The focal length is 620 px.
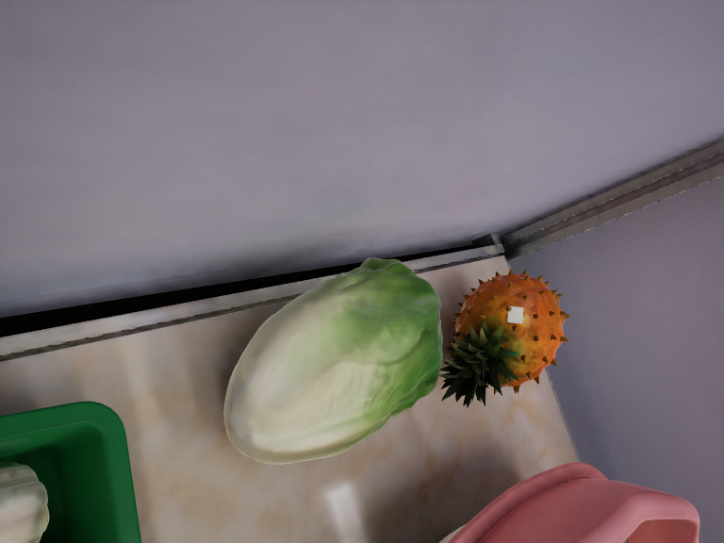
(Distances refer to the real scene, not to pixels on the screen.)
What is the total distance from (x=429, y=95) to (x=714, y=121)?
34.5cm

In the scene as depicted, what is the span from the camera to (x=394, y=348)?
405 millimetres

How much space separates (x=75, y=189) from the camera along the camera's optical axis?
24.2 cm

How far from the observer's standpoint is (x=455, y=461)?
549mm

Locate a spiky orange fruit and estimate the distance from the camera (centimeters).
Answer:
(509,316), 52.6 centimeters

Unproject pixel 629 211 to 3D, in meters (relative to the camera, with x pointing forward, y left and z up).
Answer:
(0.644, -0.276, 0.062)

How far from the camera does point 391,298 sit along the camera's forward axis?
416mm

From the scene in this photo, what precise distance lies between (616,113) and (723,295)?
346mm

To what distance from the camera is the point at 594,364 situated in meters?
0.73

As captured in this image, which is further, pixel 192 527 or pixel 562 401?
pixel 562 401

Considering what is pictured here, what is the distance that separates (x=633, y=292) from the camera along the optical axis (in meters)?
0.69

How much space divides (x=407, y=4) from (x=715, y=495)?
67.3 centimetres

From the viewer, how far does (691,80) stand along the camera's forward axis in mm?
356

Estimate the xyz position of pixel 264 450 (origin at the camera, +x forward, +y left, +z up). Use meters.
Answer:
(0.360, 0.056, -0.103)

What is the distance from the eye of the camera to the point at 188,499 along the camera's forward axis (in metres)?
0.38

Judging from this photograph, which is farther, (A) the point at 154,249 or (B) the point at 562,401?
(B) the point at 562,401

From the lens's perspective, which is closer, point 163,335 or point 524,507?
point 163,335

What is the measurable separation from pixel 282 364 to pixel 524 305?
25.3cm
